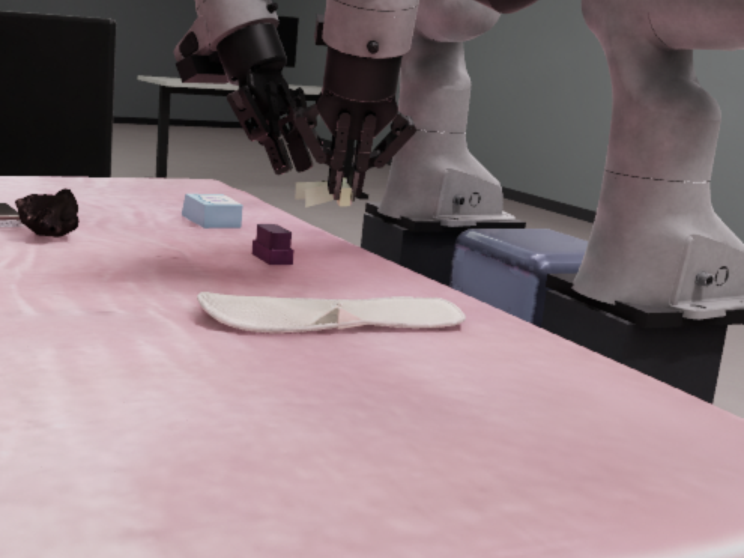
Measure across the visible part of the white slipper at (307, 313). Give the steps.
True size ≈ 26.3 cm
Edges: (205, 311), (465, 317)
Size in pixels = √((465 - 205)² + (317 - 311)²) = 260 px
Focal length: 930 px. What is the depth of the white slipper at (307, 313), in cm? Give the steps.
Distance from the camera = focal length · true size / size in pixels = 930 · 26.3 / 260 = 94.1 cm
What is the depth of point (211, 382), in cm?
72.2
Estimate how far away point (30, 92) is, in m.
2.234
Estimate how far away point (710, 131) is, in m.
0.988
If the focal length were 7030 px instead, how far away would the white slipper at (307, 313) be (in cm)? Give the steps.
Distance from the camera = focal length · true size / size in pixels = 7030 · 26.3 / 260 = 711.1 cm
